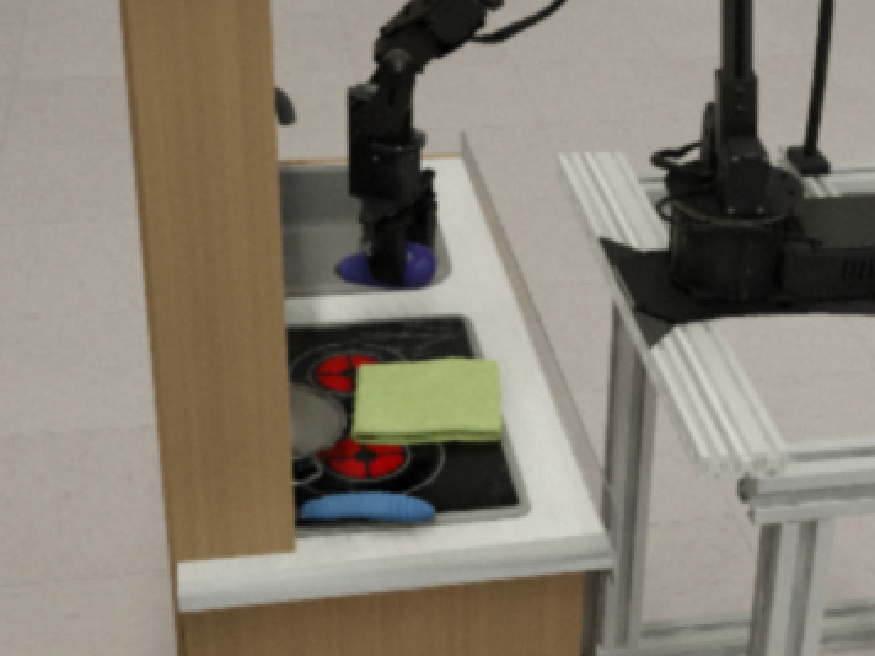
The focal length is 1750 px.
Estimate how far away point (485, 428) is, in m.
1.224
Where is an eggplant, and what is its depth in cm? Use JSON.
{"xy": [426, 264], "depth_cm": 128.3}
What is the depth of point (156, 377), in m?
1.030
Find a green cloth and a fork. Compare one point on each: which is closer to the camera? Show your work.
Green cloth: at (448, 406), depth ~ 124.3 cm
Fork: at (372, 499), depth ~ 112.7 cm
Compare the depths: 112.7 < 124.3
Closer to the camera: fork
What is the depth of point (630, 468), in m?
1.710
